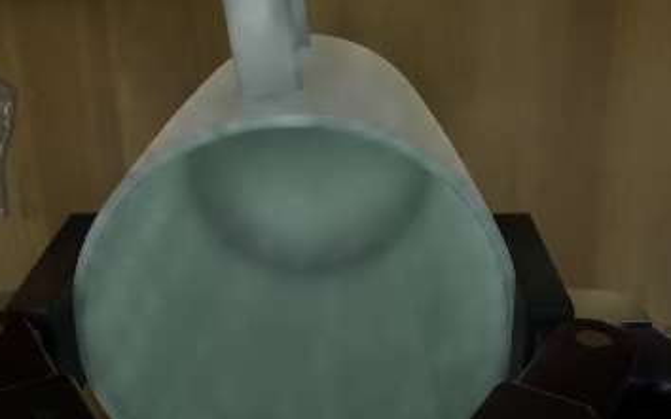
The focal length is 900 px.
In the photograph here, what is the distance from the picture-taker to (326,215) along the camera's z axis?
0.743 ft

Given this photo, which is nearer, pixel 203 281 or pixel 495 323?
pixel 495 323

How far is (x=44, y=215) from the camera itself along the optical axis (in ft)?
0.909

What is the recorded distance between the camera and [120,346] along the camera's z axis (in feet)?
0.531

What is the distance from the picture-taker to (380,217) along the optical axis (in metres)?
0.227

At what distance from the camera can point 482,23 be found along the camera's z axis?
0.832 ft

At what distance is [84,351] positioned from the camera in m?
0.148

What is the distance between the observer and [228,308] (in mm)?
206

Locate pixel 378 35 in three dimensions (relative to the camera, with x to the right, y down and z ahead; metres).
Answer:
(0.012, -0.050, 0.255)

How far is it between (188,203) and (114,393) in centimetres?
7.1

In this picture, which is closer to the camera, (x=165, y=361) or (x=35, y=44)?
(x=165, y=361)

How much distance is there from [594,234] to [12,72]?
182 millimetres

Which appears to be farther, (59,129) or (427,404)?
(59,129)

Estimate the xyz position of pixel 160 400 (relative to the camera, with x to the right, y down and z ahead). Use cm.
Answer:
(-3.2, 3.5, 16.6)

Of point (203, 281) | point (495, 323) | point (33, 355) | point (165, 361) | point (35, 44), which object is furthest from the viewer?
point (35, 44)

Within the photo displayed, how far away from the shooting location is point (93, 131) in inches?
10.48

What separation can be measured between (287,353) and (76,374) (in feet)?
0.200

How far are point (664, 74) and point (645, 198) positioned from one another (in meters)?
0.039

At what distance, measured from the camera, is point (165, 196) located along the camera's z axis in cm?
20.0

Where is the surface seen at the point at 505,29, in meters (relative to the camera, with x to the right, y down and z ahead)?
(0.048, -0.051, 0.254)

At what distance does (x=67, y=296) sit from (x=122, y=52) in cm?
13.1

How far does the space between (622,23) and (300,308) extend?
4.89 inches

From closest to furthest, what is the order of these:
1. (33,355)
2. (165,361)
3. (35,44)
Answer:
1. (33,355)
2. (165,361)
3. (35,44)
